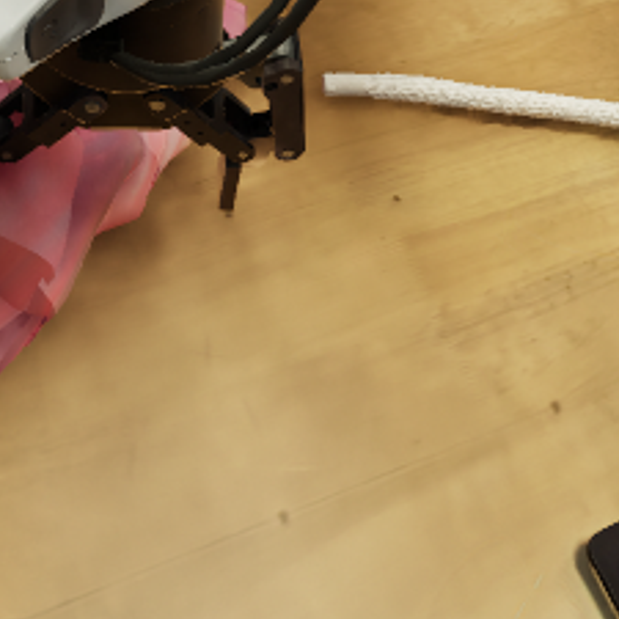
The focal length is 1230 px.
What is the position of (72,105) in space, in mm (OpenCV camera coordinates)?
(-92, -78, 486)

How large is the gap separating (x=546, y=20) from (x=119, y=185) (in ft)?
1.026

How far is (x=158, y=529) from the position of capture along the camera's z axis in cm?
56.4

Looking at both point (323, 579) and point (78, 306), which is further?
point (78, 306)

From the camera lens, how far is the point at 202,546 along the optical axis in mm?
563

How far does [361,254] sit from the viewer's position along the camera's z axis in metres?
0.655

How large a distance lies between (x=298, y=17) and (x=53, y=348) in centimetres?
28.4

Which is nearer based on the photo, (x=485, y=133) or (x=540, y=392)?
(x=540, y=392)

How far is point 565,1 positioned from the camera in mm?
765

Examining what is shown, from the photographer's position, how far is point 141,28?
42.7 centimetres

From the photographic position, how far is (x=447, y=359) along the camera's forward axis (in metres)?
0.631

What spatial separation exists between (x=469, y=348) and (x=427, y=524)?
101 millimetres

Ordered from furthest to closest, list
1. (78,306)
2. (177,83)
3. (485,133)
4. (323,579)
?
(485,133) → (78,306) → (323,579) → (177,83)

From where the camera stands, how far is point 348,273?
0.648 meters

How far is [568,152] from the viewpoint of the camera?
708 millimetres

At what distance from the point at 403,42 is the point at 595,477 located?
0.924 feet

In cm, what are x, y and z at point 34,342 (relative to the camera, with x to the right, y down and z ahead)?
(-13.5, 1.6, 60.2)

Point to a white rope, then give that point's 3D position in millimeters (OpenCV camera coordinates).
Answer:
[364, 83], at (31, -125, 697)
